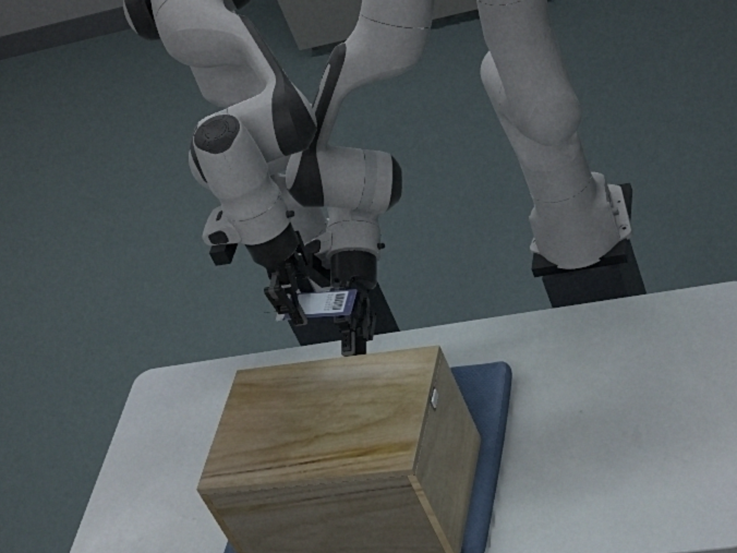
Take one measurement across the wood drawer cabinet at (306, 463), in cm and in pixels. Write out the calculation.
Actual size ~ 43.0 cm
Endpoints: (202, 471), (478, 451)
Size in pixels = sqrt((478 - 202)**2 + (471 - 451)**2) = 277 px
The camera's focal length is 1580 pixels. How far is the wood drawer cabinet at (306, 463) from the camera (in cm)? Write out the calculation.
Distance from the camera = focal length * actual size / size in pixels = 1580 * 43.0 / 277 = 245.3 cm
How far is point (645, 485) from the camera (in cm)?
238.2
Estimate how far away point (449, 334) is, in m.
2.797
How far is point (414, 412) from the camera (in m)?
2.298
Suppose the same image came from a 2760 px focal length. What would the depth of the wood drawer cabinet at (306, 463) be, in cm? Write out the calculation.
Distance from the camera = focal length * actual size / size in pixels = 2760 * 43.0 / 277 = 428.4 cm
